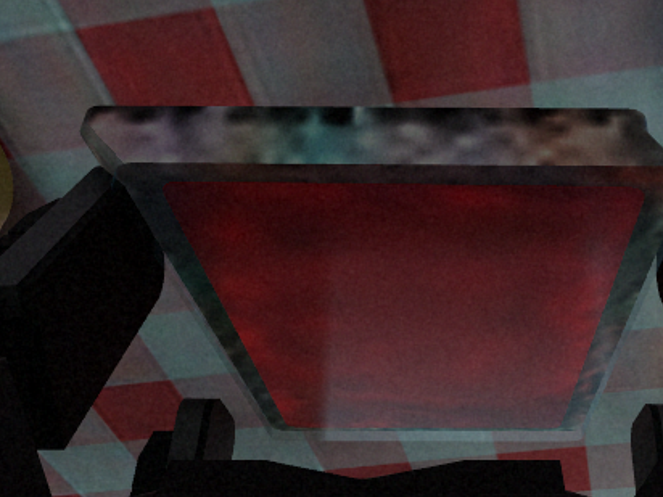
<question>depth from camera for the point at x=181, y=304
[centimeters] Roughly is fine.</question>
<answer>32 cm</answer>
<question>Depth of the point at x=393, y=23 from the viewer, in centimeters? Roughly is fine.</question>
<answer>22 cm</answer>
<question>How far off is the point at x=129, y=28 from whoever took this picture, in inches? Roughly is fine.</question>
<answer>9 in</answer>
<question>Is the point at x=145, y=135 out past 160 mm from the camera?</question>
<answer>no</answer>
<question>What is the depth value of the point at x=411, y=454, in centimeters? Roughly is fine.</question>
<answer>38 cm</answer>
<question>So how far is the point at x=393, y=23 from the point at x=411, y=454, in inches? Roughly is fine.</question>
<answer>9 in</answer>
